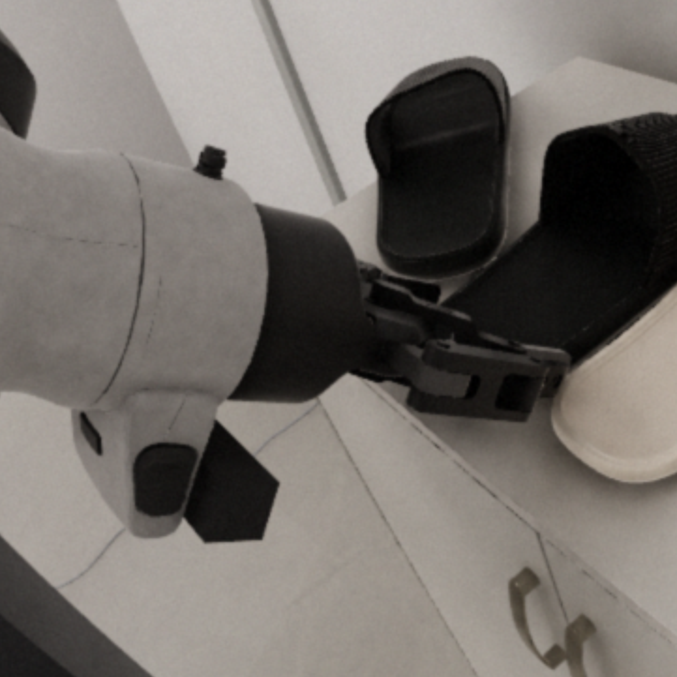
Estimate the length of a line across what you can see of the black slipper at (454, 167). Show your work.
Actual size ≈ 9.2 cm
Endpoints: (377, 176), (509, 162)
Apparent size = √((509 − 377)² + (176 − 162)²) = 133 px
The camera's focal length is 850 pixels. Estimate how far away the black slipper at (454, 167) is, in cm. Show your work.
Depth = focal length × actual size ÷ apparent size = 850 × 9.2 ÷ 133 = 58.8 cm
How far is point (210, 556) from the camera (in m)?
1.519
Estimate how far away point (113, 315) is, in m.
0.238
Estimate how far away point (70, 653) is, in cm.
61.2
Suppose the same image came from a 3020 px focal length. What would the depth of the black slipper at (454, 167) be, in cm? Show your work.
Depth = focal length × actual size ÷ apparent size = 3020 × 9.2 ÷ 133 = 208.9 cm
